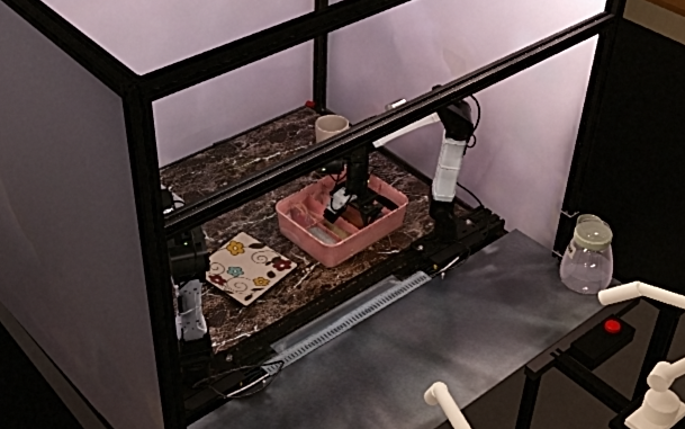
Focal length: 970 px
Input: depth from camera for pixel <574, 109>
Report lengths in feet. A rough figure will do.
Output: 8
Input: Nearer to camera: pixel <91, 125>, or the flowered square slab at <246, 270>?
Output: pixel <91, 125>
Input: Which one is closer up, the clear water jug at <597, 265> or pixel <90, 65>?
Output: pixel <90, 65>
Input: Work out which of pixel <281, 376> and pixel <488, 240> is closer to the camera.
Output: pixel <281, 376>
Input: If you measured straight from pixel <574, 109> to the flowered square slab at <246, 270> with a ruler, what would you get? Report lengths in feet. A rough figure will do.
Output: 3
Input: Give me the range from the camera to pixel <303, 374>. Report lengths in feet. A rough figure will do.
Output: 7
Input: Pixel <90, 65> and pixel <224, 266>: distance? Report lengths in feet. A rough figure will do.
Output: 4
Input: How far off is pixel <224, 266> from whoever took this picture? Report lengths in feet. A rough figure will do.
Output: 8
